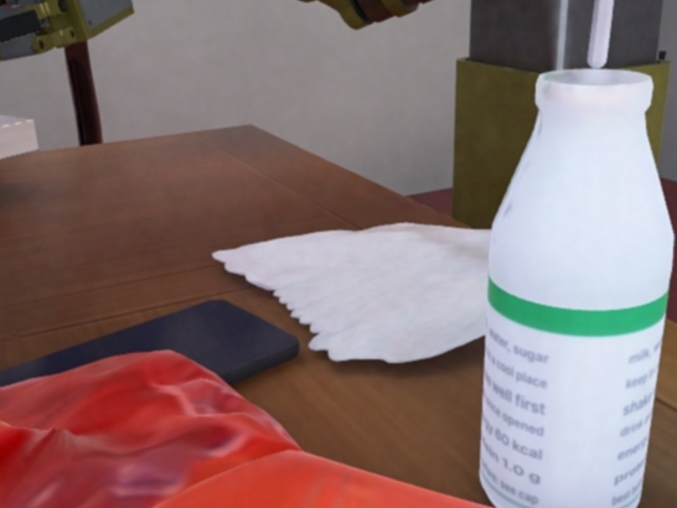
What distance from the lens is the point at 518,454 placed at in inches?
9.77

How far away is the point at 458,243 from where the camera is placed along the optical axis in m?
0.447

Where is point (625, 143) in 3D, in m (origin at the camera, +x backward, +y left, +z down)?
(-0.219, -0.076, -0.029)

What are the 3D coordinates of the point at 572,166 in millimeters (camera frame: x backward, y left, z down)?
(-220, -62, -23)

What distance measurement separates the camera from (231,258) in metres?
0.469

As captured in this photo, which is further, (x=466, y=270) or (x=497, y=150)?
(x=497, y=150)

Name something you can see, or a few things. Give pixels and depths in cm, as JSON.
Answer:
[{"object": "white cloth", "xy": [342, 288], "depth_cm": 42.3}, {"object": "small white milk bottle", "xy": [605, 291], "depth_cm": 22.1}]

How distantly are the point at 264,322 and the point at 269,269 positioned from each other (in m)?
0.067

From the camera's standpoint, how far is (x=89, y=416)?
0.868 ft

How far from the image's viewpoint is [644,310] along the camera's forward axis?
227mm

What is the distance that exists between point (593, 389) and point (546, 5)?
1.641ft

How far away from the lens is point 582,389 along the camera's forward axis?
0.232 metres

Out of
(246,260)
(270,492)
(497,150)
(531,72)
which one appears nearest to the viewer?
(270,492)

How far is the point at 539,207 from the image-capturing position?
8.87 inches

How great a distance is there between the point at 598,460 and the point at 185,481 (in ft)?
0.393

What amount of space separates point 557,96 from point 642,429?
0.339ft

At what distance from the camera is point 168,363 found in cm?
31.1

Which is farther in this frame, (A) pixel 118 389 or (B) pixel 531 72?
(B) pixel 531 72
